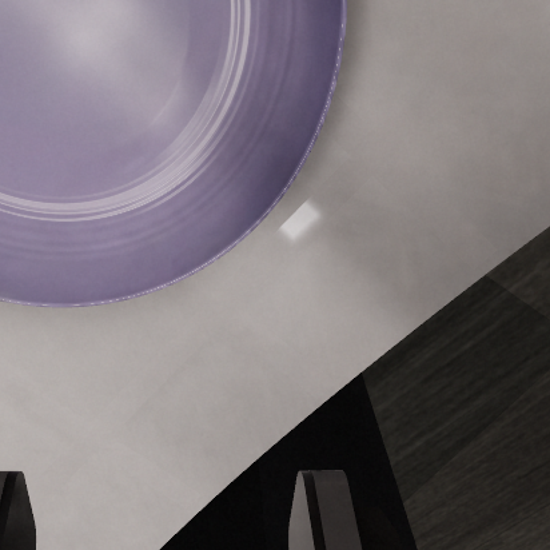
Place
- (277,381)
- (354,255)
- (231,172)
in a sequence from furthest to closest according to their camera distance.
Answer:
(277,381), (354,255), (231,172)

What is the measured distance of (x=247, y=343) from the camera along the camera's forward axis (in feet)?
1.113

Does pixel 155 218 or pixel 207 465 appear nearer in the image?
pixel 155 218

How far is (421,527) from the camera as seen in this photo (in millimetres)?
1332

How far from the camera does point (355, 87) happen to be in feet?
0.973

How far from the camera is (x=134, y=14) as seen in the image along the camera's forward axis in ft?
0.897

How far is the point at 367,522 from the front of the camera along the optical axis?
0.380 ft

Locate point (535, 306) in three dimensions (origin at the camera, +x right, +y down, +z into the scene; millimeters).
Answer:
(365, 48, 1156)

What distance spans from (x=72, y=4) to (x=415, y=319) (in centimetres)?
18.3

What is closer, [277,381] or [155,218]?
[155,218]

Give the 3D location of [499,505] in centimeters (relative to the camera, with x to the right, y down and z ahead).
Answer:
(37.4, 38.5, 132.0)

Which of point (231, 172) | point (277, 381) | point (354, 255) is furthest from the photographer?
point (277, 381)

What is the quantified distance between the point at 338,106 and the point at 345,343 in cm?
10.2

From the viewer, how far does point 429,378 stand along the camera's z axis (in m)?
1.196

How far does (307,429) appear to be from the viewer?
0.593 metres

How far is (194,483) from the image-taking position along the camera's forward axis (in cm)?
37.2

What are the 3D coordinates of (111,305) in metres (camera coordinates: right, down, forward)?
(-0.069, 0.012, 0.326)

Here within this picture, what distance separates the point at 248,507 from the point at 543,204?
265 mm

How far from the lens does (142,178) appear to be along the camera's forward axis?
0.298 meters

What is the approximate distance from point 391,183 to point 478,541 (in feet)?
3.913

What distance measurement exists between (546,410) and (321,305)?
1.008 metres

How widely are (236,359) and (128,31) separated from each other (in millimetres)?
142

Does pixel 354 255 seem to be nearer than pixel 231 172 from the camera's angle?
No
